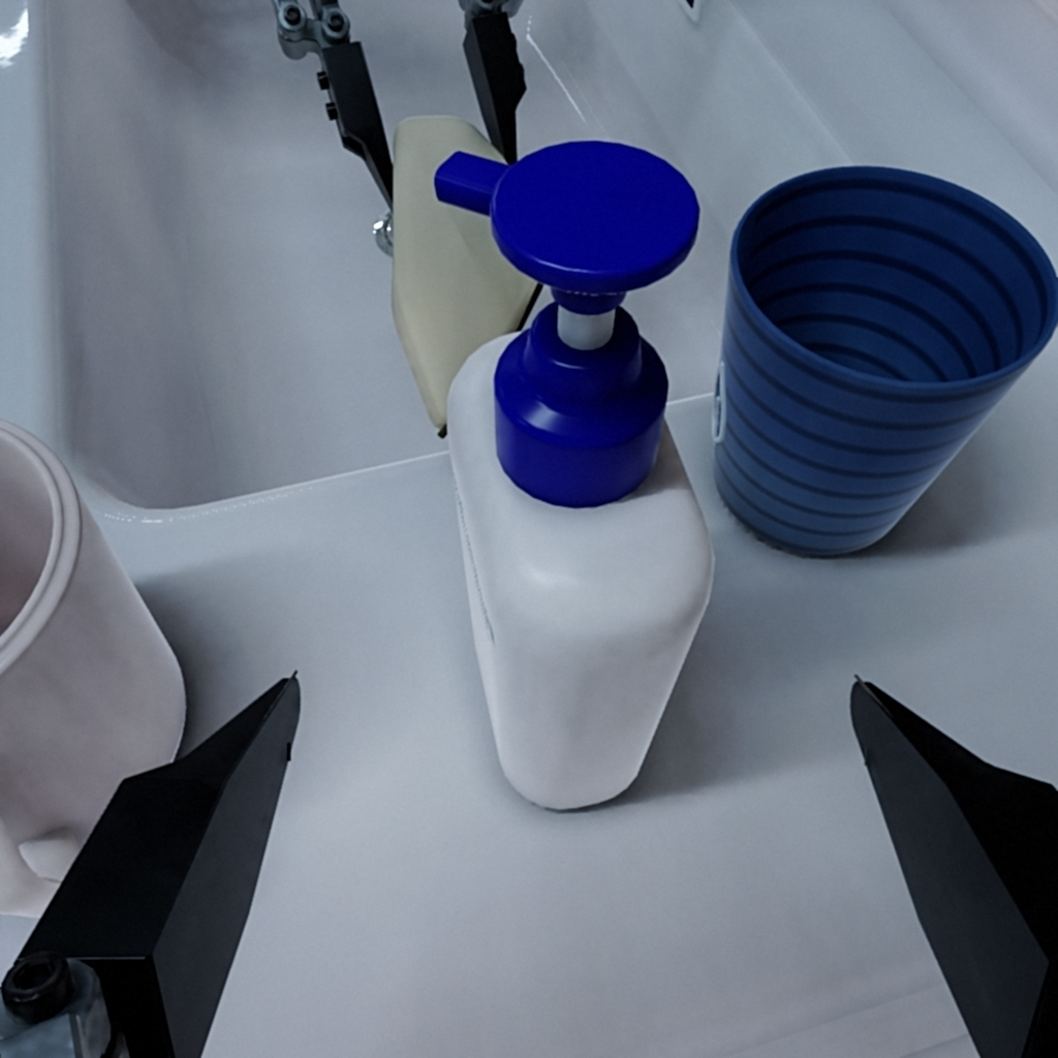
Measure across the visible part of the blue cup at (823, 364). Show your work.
True size: about 10.9 cm
Endpoints: (718, 492), (969, 190)
Size in pixels = sqrt((969 - 718)^2 + (492 - 190)^2) = 393 px
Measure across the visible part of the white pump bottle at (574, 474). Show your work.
True size: about 4.6 cm
Endpoints: (453, 481), (684, 468)
Size in pixels = sqrt((684 - 453)^2 + (481 - 468)^2) = 231 px
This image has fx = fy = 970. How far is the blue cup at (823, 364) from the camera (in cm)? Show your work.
Distance from the camera = focal length * true size / size in pixels = 970 * 10.9 / 393 = 26.9 cm
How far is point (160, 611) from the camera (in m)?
0.29
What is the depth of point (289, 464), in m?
0.50
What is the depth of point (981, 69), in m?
0.43
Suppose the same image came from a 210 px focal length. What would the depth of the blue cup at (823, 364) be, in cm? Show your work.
Distance from the camera = focal length * true size / size in pixels = 210 * 10.9 / 393 = 5.8 cm
